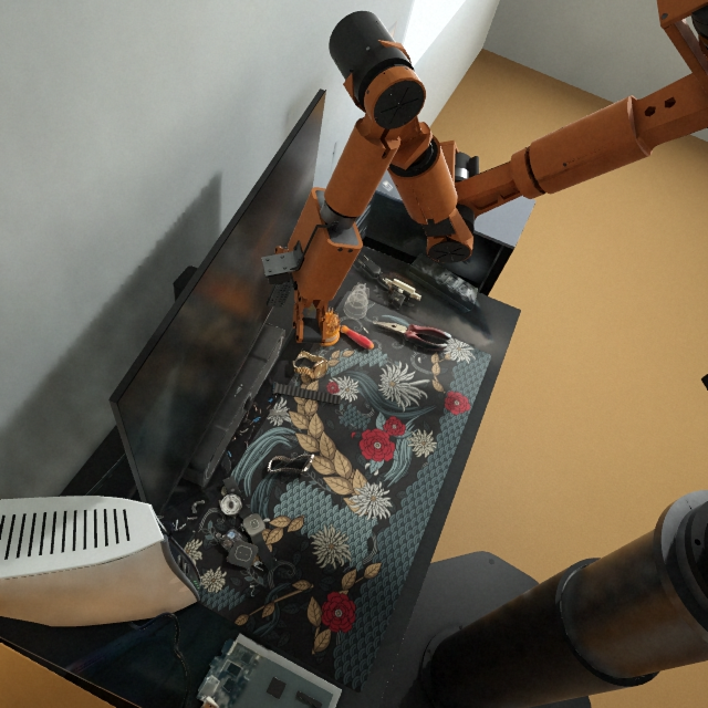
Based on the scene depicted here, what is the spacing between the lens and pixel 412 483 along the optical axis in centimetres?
110.8

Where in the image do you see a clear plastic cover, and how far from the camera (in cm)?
[353, 302], 126.5 cm

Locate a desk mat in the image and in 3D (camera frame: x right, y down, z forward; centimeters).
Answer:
(354, 534), at (0.1, 31.0, 103.6)

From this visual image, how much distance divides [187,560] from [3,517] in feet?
0.91

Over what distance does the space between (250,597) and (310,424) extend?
325 millimetres

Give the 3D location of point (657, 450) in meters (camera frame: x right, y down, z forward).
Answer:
(1.091, 0.348, 2.169)

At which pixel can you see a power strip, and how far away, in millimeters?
(437, 274), 1390 millimeters

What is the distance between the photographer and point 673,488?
6.860ft

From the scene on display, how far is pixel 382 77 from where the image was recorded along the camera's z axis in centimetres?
49.1

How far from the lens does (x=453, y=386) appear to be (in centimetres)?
124.8

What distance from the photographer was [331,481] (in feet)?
3.55

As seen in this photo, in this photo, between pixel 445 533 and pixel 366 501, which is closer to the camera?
pixel 366 501

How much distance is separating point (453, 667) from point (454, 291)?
767 millimetres

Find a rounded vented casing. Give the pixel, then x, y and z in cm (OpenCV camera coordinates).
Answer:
(107, 575), at (-26.9, 24.2, 65.9)

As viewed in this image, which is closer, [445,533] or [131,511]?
[131,511]

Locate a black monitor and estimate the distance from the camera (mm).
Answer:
(205,323), 791 mm

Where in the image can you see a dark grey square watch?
(238, 552)

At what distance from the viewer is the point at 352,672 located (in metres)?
0.92

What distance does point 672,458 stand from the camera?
2161mm

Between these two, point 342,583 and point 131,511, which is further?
point 342,583

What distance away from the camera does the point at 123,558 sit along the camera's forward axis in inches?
24.95

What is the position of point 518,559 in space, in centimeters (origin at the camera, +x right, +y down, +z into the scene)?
(50.2, 62.7, 184.5)

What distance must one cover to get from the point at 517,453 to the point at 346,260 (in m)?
1.62
